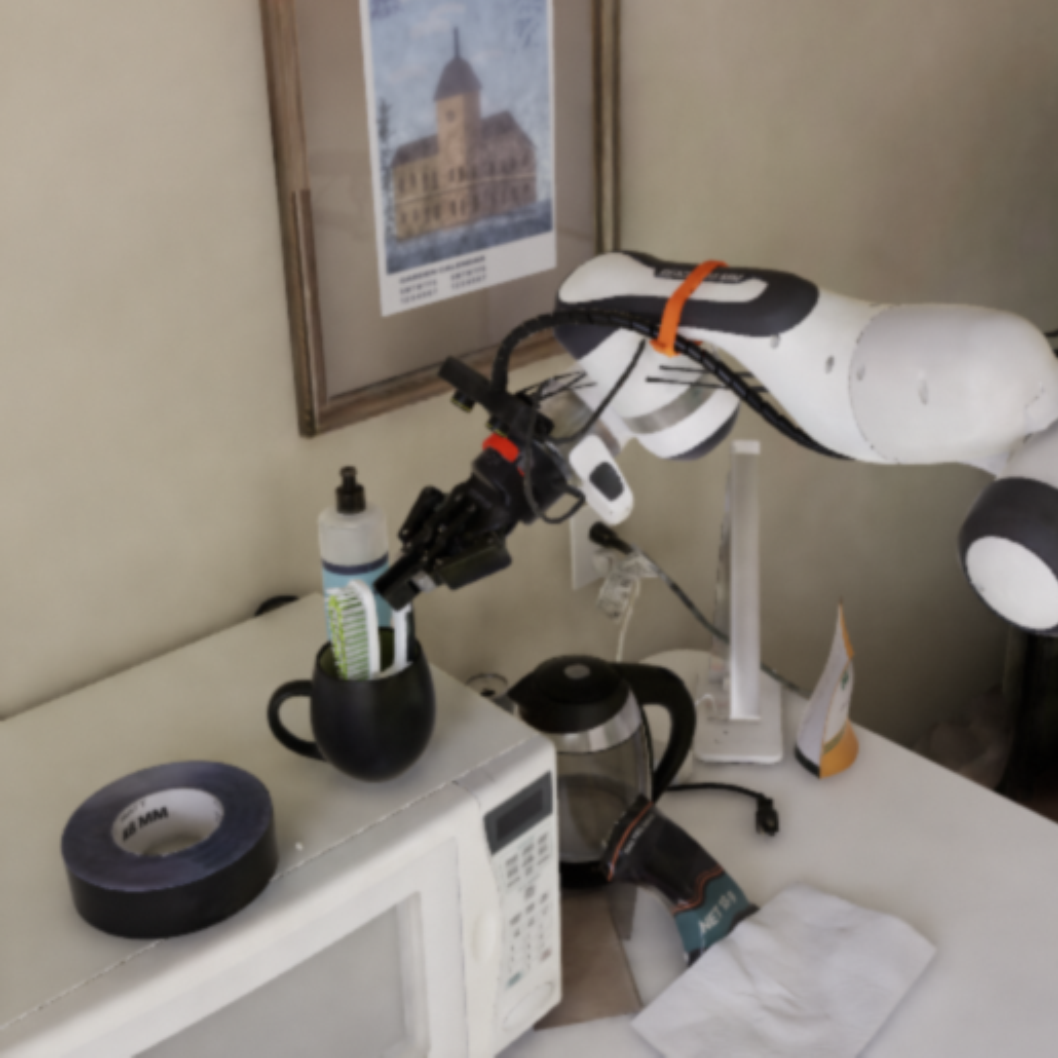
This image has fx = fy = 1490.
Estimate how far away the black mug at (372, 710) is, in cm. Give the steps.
Real size ≈ 14.0 cm
Endpoints: (267, 715), (437, 708)
Apparent size = sqrt((437 - 267)^2 + (715 - 708)^2) = 170 px
Distance = focal length * real size / apparent size = 1490 * 14.0 / 170 = 122.7 cm
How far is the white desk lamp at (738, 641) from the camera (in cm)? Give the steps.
Real size ≈ 39.8 cm
Endpoints: (738, 440), (738, 764)
Apparent size = 764 - 440 = 324 px
Distance = focal length * real size / apparent size = 1490 * 39.8 / 324 = 183.0 cm
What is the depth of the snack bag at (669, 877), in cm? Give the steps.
Real size ≈ 15.6 cm
Endpoints: (617, 822), (725, 937)
Apparent size = sqrt((725 - 617)^2 + (937 - 822)^2) = 158 px
Distance = focal length * real size / apparent size = 1490 * 15.6 / 158 = 147.1 cm
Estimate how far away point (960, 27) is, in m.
2.197
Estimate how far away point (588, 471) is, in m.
1.247
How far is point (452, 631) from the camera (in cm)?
176.0
